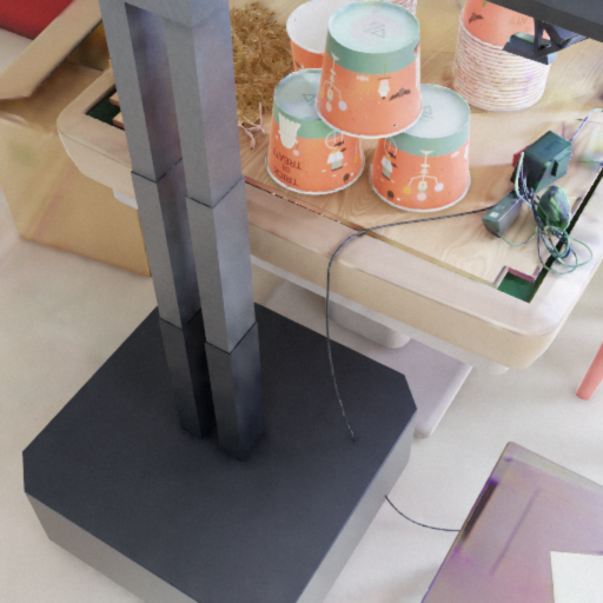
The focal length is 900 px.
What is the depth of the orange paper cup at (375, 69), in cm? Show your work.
Real span: about 14.2 cm
Edges: (321, 69), (420, 69)
Span in pixels = 420 - 321 = 99 px
Depth = focal length * real span / span in pixels = 900 * 14.2 / 99 = 129.1 cm
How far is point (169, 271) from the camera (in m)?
1.377
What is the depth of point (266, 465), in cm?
171.5
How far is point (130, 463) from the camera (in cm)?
172.0
